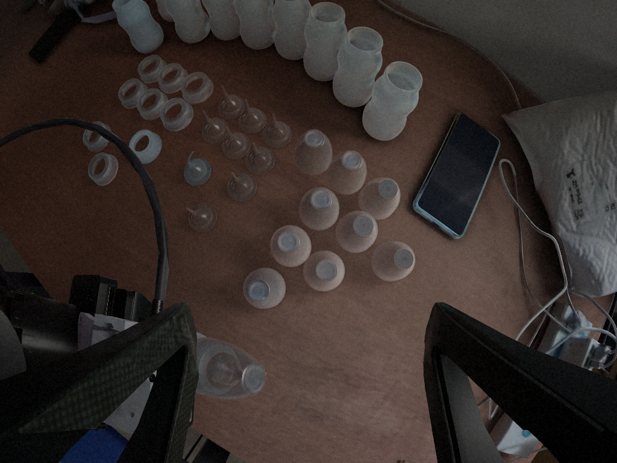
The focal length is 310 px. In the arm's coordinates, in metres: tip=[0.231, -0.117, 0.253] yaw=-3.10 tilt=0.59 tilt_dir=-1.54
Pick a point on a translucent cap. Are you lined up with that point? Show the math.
Translucent cap: pixel (385, 260)
Where the gripper would land: (307, 288)
Gap right in the image ≈ 0.077 m
Gap up in the image ≈ 0.029 m
Image right, in the arm's axes = (cos(yaw), sin(yaw)) = (cos(-3.10), sin(-3.10)) = (-0.999, -0.042)
Image up, in the arm's axes = (-sin(yaw), cos(yaw)) = (0.042, -0.999)
Move = gap right × image right + gap up × image up = 0.077 × (-0.999, -0.042) + 0.029 × (0.042, -0.999) = (-0.076, -0.032) m
Goal = tip + move = (0.231, -0.117) + (-0.076, -0.032) = (0.155, -0.149) m
Length of the move = √((-0.076)² + (-0.032)²) = 0.082 m
Lined up (within 0.02 m)? 0.082 ≥ 0.02, so no
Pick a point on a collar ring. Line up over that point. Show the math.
Collar ring: pixel (168, 84)
Where the gripper would land: (307, 288)
Gap right in the image ≈ -0.185 m
Gap up in the image ≈ 0.259 m
Image right, in the arm's axes = (cos(yaw), sin(yaw)) = (cos(-3.10), sin(-3.10)) = (-0.999, -0.042)
Image up, in the arm's axes = (-sin(yaw), cos(yaw)) = (0.042, -0.999)
Move = gap right × image right + gap up × image up = -0.185 × (-0.999, -0.042) + 0.259 × (0.042, -0.999) = (0.196, -0.251) m
Goal = tip + move = (0.231, -0.117) + (0.196, -0.251) = (0.427, -0.368) m
Length of the move = √(0.196² + (-0.251)²) = 0.318 m
Lined up to begin with (within 0.02 m)? 0.318 ≥ 0.02, so no
